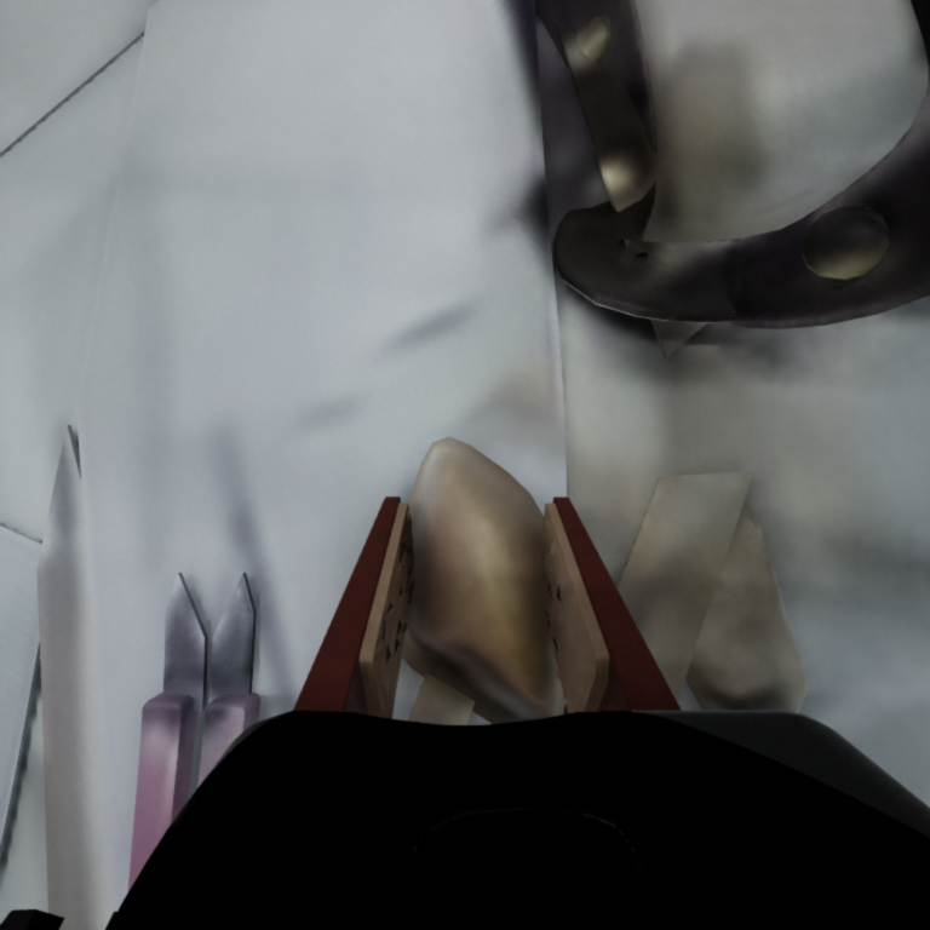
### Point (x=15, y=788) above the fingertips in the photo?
no

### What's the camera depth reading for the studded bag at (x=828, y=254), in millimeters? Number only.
72

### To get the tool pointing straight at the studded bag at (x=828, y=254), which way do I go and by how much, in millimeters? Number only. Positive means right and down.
(67, -61)

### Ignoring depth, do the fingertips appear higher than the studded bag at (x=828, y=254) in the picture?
no

